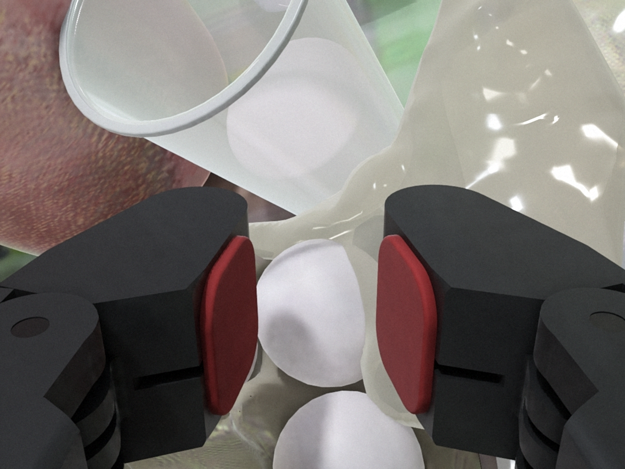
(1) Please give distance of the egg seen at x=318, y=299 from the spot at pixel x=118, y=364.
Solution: 79mm
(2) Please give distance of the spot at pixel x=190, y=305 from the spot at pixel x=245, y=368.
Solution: 35mm
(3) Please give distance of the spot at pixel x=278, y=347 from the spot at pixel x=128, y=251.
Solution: 78mm
